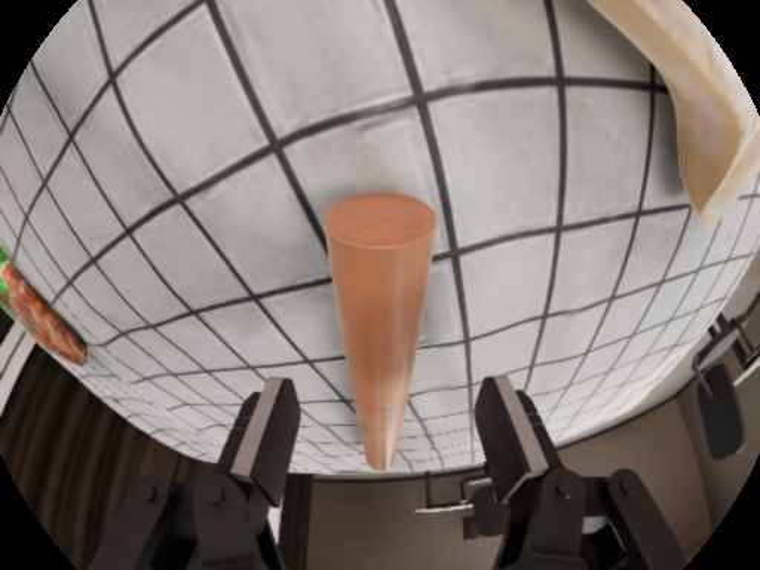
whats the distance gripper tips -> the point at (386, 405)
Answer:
22 millimetres
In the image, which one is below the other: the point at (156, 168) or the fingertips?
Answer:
the fingertips
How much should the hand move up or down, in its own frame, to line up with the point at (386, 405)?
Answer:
18 millimetres down
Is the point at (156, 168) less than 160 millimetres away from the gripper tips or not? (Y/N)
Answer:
Y
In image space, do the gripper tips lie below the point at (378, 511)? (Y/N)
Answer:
N
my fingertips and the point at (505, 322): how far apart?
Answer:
60 millimetres
